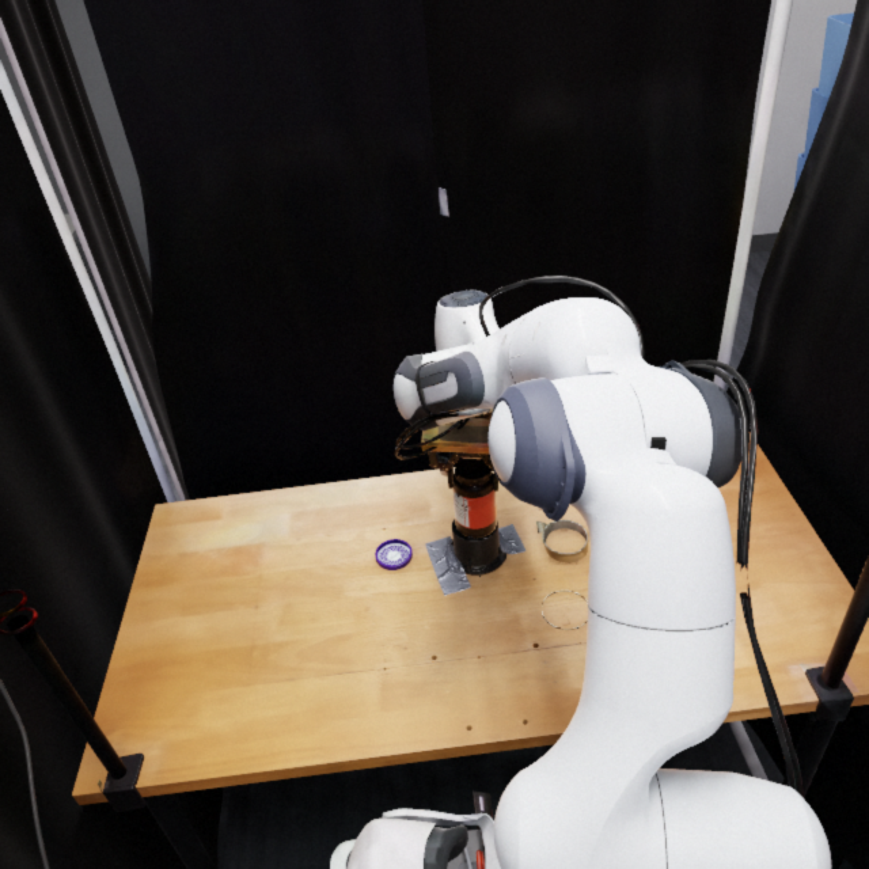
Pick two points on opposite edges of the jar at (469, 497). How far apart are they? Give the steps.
True span ≈ 7.1 cm
Opposite edges: (453, 499), (496, 496)
Span in pixels = √((496 − 453)² + (499 − 496)²) = 43 px
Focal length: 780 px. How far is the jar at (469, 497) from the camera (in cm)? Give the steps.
Distance = focal length × true span ÷ span in pixels = 780 × 7.1 ÷ 43 = 128.8 cm
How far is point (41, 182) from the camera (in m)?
1.415
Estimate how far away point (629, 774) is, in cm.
56.4
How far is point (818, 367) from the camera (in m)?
1.386
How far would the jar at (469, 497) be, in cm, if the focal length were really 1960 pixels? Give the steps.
Distance = focal length × true span ÷ span in pixels = 1960 × 7.1 ÷ 43 = 323.6 cm
